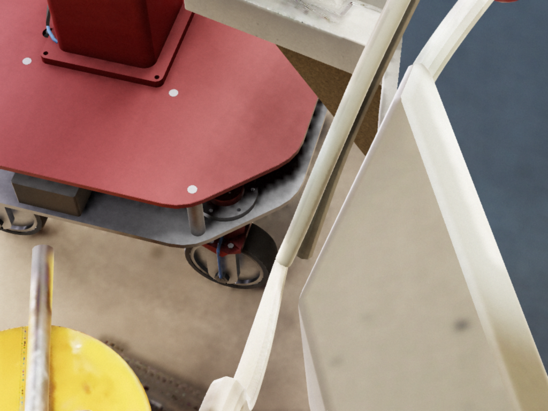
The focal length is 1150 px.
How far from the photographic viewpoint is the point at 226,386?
0.399 m

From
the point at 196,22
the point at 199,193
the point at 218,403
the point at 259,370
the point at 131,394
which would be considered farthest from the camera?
the point at 196,22

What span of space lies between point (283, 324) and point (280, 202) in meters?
0.229

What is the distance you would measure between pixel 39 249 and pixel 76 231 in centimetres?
46.5

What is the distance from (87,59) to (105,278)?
357 millimetres

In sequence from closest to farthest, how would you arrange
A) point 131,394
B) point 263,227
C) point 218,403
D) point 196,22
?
1. point 218,403
2. point 131,394
3. point 196,22
4. point 263,227

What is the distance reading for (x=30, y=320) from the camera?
1.244 meters

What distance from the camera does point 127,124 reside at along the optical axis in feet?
4.826

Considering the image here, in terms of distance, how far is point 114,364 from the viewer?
123.6 centimetres

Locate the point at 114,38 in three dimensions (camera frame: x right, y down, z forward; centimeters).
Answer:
(-20.4, -21.4, 147.2)

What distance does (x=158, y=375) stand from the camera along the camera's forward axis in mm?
1618

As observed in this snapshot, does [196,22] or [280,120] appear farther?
[196,22]

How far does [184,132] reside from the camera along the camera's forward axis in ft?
4.797

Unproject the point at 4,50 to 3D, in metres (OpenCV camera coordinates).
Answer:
(-0.364, -0.209, 1.546)

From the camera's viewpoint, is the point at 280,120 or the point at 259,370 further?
the point at 280,120

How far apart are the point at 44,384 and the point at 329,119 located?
810mm

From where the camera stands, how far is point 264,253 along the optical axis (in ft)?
5.254

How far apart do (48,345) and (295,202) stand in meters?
0.631

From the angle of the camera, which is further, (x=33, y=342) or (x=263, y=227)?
(x=263, y=227)

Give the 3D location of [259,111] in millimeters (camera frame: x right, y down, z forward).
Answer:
(-18, -122, 1479)

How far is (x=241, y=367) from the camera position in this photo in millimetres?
465

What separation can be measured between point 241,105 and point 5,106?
308 millimetres

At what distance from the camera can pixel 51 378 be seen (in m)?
1.229
